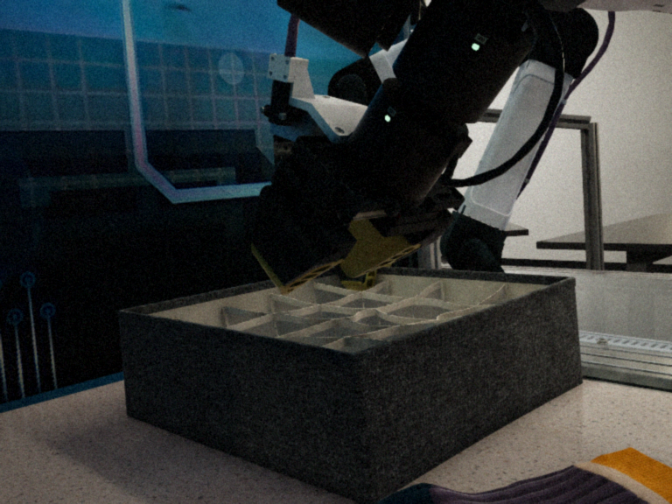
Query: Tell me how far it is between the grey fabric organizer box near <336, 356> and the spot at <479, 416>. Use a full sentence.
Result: Measured point to point, the grey fabric organizer box near <336, 356> and the spot at <479, 416> are 0.163 m apart.
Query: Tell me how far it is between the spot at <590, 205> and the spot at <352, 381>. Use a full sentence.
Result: Measured point to point, the spot at <590, 205> and the spot at <352, 381> are 1.289 m apart.
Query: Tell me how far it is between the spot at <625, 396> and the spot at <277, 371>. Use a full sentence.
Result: Measured point to point, the spot at <625, 396> and the spot at <277, 371> are 0.330 m apart.
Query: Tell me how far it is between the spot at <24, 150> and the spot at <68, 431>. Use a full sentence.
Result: Measured point to point, the spot at <24, 150> and the spot at <68, 431> are 0.326 m apart.
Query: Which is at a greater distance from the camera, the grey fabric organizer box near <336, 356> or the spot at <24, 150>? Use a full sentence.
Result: Between the grey fabric organizer box near <336, 356> and the spot at <24, 150>, the more distant from the lens is the spot at <24, 150>.
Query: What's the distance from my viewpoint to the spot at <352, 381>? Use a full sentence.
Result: The spot at <352, 381> appears at a camera distance of 0.441 m.
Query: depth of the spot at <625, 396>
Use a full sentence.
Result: The camera sees the spot at <625, 396> at a depth of 0.623 m.
